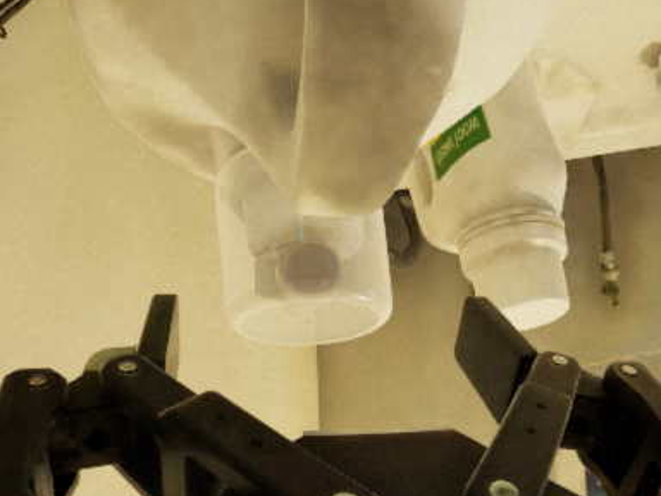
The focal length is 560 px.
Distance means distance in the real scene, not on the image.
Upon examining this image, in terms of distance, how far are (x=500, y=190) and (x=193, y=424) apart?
0.282 m

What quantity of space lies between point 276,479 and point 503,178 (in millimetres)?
287

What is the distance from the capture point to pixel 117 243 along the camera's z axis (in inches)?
14.74

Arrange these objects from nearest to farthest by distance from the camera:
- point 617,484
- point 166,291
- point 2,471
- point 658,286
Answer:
point 2,471 < point 617,484 < point 166,291 < point 658,286

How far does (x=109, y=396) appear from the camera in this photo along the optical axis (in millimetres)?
104

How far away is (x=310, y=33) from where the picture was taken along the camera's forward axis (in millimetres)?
93

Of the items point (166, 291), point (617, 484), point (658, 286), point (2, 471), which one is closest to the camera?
point (2, 471)

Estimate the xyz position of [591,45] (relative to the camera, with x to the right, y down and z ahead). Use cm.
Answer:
(23.0, -17.2, 43.1)

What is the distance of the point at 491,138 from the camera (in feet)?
1.103

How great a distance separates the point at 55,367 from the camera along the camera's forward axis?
287mm

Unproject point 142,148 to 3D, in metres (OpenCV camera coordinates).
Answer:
(-0.150, -0.082, 0.431)

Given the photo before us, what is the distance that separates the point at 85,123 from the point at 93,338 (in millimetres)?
150

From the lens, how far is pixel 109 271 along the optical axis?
1.175ft

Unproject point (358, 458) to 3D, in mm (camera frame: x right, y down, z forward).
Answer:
(6, 36, 93)

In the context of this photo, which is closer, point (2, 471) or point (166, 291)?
point (2, 471)

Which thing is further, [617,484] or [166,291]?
[166,291]

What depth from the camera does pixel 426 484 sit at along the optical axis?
87 mm

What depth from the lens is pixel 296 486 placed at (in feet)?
0.246

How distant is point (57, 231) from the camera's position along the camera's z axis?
12.21 inches

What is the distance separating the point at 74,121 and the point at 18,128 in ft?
0.200

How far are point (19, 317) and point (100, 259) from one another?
0.091m

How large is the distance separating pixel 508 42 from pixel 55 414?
0.168 metres

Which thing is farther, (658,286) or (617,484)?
(658,286)
